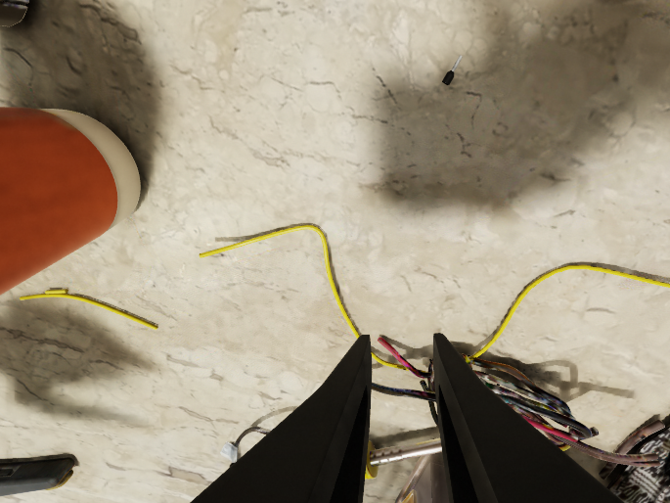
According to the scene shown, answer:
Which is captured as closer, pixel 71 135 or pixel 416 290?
pixel 71 135

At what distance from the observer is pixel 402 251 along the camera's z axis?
0.652 ft

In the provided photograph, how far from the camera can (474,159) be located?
16.3 centimetres

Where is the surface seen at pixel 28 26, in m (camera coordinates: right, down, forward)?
(-0.150, -0.116, 0.181)

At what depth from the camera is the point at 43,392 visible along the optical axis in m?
0.320

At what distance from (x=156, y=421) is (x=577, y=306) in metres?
0.330

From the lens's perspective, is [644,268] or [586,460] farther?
[586,460]

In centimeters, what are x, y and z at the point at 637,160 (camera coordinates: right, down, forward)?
(16.3, -4.9, 14.4)

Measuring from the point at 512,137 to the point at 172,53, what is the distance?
0.180m

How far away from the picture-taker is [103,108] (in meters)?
0.194

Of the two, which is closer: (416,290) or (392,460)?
(416,290)

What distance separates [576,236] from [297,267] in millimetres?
170

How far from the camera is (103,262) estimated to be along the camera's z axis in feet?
0.807

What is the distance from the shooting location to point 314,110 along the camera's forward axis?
169 millimetres

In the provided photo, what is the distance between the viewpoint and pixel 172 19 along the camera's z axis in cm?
16.4

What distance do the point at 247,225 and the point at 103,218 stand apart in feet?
0.222

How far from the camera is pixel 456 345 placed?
225mm
